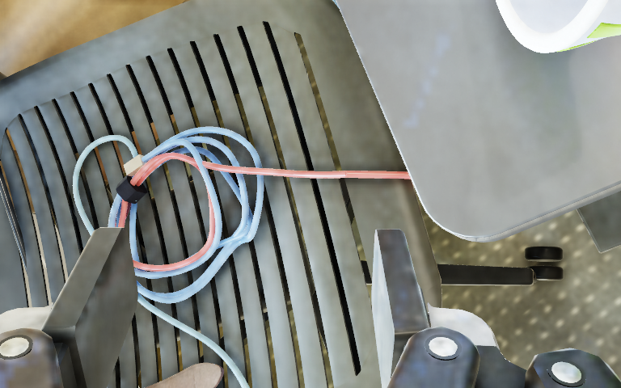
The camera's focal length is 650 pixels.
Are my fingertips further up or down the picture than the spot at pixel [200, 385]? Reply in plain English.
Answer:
The fingertips are further up in the picture.
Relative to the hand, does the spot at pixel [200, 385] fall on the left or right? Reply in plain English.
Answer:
Left, judging by the image.
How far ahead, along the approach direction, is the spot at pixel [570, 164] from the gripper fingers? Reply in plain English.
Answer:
Looks like 0.059 m.
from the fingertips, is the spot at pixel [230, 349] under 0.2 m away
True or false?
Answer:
false
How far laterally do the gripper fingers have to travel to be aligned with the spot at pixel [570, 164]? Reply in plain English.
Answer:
Roughly 0.098 m right.
